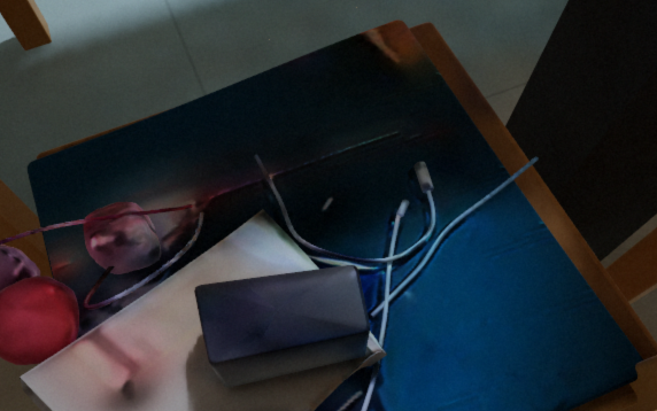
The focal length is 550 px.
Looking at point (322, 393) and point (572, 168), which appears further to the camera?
point (572, 168)

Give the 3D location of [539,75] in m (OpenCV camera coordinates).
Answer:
(0.224, -0.140, 0.641)

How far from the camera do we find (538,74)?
64.4cm

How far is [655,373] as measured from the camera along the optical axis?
1.292ft

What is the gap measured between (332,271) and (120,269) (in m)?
0.18

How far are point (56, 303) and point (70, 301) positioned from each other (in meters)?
0.01

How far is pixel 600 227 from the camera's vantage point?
0.71m

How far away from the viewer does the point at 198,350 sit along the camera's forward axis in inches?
14.95

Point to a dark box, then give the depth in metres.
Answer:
[247,318], 0.335 metres

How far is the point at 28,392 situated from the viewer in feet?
1.26

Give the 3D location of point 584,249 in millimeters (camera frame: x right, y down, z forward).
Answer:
(205, 38, 476)

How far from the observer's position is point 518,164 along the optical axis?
1.688 ft

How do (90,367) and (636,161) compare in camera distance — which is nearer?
(90,367)

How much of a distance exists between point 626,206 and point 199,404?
0.53 metres

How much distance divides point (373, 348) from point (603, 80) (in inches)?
12.76

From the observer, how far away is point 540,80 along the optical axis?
64.0 cm

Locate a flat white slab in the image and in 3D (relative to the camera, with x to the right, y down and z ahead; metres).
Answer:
[105, 398], at (-0.157, 0.135, 0.360)

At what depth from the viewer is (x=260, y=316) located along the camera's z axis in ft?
1.10
